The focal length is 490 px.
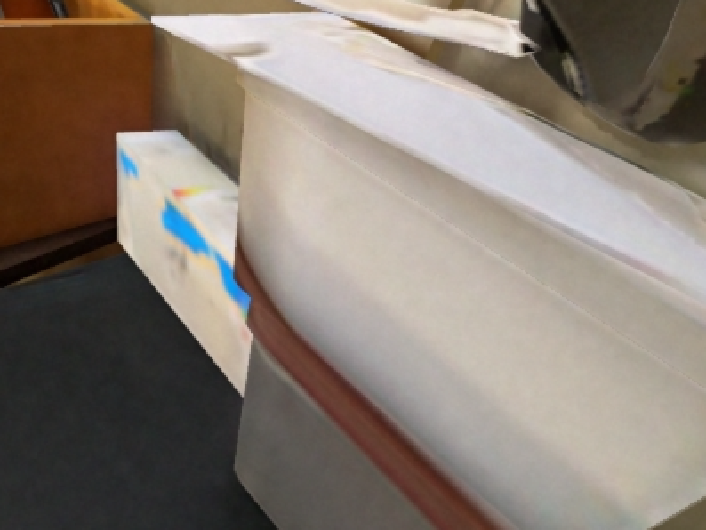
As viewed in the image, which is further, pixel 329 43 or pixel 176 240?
pixel 176 240

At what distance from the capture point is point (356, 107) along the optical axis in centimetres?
13.9

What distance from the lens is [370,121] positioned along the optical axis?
0.13 m

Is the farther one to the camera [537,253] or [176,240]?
[176,240]

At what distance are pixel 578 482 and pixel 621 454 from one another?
0.068 feet

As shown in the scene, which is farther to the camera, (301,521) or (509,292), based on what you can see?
(301,521)

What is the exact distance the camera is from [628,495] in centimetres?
14.4

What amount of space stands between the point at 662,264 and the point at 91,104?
1.296ft

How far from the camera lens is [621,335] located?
124 mm

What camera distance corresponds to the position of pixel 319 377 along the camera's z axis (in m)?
0.21

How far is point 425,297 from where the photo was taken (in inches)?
6.38

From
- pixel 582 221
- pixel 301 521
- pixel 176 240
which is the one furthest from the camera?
pixel 176 240

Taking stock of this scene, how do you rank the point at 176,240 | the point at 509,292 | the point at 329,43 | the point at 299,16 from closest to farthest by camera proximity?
the point at 509,292, the point at 329,43, the point at 299,16, the point at 176,240

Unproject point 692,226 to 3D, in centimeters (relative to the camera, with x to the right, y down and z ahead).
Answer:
(10.1, -1.1, 13.7)

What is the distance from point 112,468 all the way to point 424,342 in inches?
9.02

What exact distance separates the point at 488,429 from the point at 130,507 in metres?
0.22

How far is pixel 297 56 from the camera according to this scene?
0.539ft

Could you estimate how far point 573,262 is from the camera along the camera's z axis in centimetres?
12.2

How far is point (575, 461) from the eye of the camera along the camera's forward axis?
0.15 m

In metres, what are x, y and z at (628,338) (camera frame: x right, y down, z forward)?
(0.070, 0.019, 0.121)

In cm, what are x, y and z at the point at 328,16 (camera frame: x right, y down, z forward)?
(-1.2, -11.6, 22.0)

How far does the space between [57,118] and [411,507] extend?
35.0 cm
